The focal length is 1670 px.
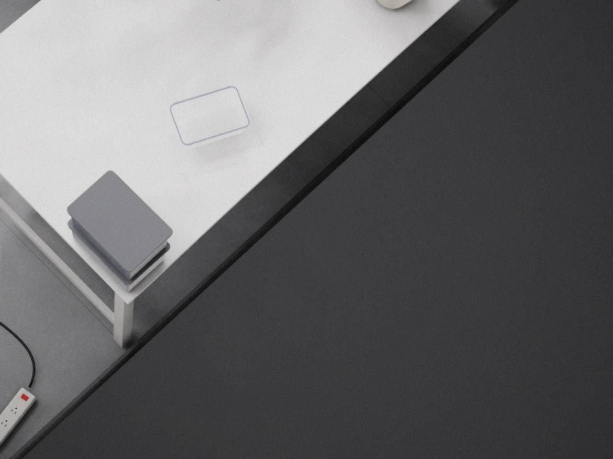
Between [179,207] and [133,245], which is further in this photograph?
[179,207]

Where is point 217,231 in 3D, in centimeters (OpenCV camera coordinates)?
(-28.6, 0.5, 535.6)

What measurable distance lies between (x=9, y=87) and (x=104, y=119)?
0.28 meters

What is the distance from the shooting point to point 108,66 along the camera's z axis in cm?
467.5

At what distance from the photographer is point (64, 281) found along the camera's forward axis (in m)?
5.25

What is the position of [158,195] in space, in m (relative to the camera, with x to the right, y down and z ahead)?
(-0.408, -0.093, 4.581)

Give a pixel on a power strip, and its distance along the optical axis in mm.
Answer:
(21, 403), 5086 mm

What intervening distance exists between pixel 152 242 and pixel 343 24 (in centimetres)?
96.3

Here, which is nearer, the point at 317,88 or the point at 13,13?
the point at 317,88

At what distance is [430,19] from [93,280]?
4.460 ft

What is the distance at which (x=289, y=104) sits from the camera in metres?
4.71

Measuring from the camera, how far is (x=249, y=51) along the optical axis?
473.8 centimetres

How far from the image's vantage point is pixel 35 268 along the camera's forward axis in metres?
5.25

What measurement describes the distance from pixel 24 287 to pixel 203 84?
3.269ft

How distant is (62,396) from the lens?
5143 mm

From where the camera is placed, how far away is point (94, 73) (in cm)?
466.3

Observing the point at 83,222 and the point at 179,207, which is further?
the point at 179,207

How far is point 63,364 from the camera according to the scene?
5172 millimetres
